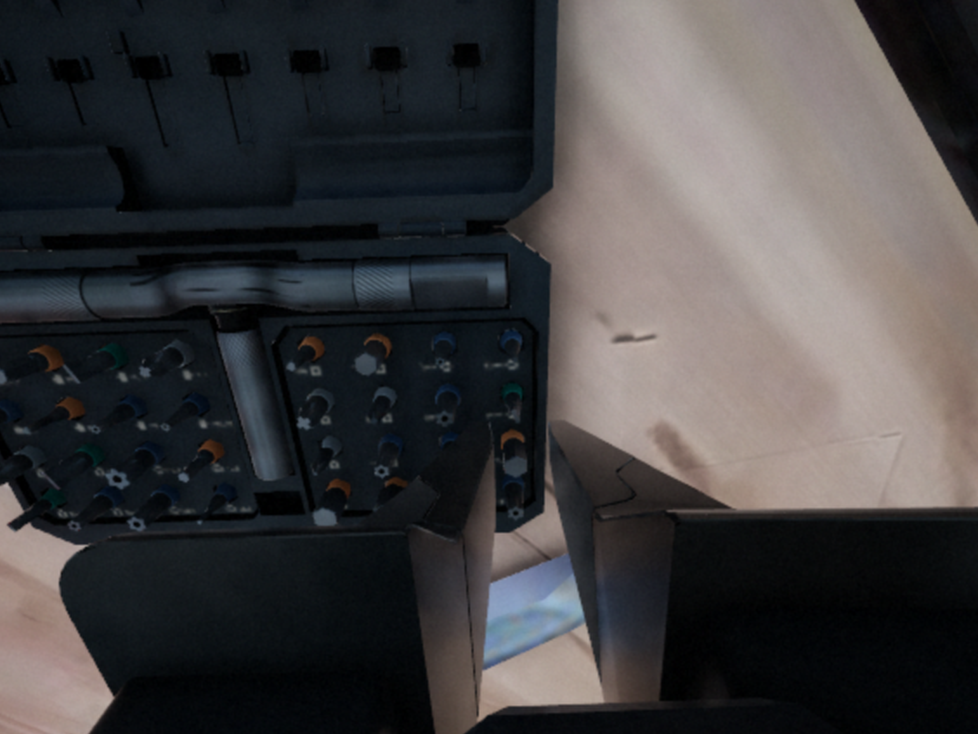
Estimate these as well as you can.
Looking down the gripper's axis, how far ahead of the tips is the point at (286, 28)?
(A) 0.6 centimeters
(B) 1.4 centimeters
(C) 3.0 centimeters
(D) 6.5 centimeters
(C)

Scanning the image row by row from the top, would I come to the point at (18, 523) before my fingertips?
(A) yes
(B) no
(B)

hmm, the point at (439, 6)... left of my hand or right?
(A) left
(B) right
(A)

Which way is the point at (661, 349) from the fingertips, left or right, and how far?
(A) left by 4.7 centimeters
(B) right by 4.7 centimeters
(B)

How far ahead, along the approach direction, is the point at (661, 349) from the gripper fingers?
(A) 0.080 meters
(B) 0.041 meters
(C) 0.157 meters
(B)

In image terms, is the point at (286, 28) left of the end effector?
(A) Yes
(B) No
(A)

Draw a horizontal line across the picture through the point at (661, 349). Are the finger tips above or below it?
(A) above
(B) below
(B)

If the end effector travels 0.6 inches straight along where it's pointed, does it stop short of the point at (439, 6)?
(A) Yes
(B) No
(A)

